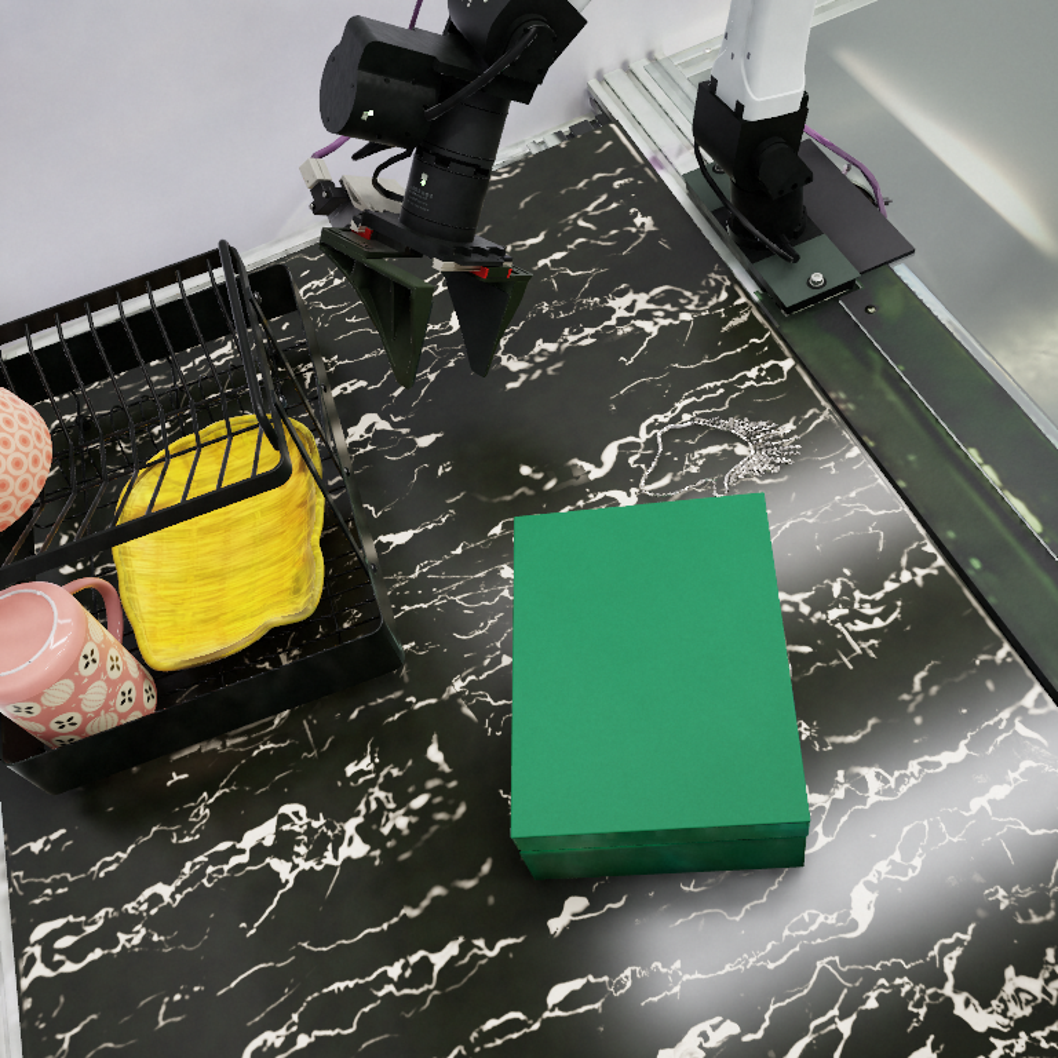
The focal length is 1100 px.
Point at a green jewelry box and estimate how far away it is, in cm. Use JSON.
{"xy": [690, 612], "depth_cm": 70.7}
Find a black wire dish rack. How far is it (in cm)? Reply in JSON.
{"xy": [226, 703], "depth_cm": 76.2}
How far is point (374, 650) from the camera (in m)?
0.767
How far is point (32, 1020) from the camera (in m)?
0.726
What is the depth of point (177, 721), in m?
0.761
